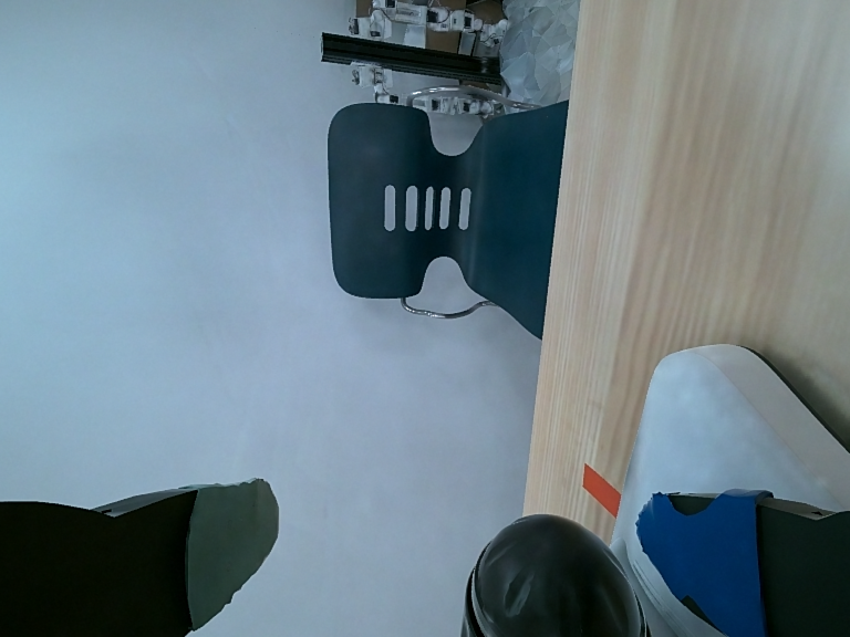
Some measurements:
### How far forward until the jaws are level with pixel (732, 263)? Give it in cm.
6 centimeters from the fingertips.

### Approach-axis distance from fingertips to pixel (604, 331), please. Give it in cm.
About 14 centimeters, forward only.

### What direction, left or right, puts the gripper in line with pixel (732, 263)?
I'd say right.

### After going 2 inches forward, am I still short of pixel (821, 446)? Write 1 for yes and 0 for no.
0

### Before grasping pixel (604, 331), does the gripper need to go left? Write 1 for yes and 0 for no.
0

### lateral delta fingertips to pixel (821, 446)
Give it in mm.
Close to 133 millimeters right.

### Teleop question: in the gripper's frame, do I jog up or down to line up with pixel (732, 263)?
Move the gripper up.

